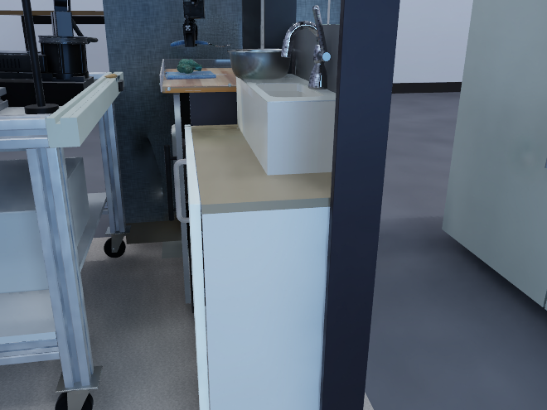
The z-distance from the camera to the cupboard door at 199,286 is 0.586 m.
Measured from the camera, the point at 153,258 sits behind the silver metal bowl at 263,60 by 0.574 m.
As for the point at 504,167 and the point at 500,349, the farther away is the point at 504,167.
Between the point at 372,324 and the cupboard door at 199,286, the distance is 0.628 m.
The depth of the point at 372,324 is 1.103 m.
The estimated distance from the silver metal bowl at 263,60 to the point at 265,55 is 0.009 m.
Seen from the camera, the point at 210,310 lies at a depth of 0.598 m.
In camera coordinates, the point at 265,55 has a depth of 0.813 m.
